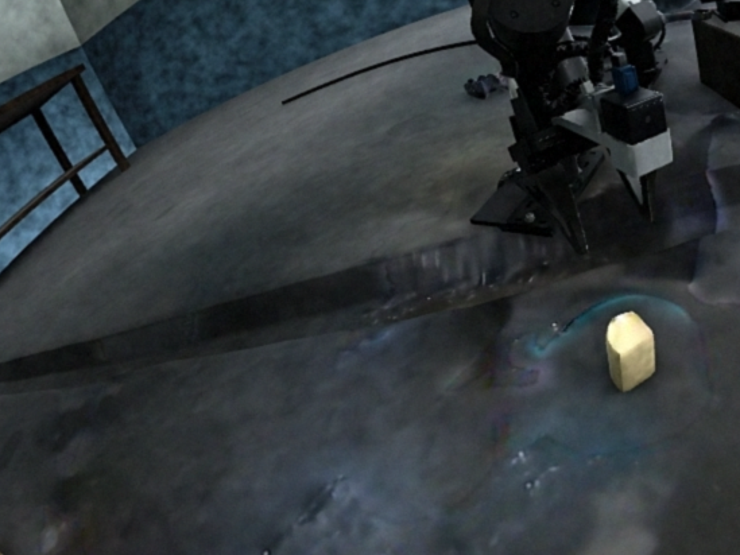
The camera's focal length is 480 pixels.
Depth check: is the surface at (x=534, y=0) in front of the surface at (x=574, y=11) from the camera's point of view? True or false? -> true
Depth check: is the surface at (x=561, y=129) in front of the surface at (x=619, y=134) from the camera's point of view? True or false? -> false
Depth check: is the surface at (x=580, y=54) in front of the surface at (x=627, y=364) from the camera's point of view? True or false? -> true
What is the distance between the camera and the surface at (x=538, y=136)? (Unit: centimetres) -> 30.9
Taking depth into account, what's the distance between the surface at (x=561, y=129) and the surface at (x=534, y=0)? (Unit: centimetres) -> 9.9
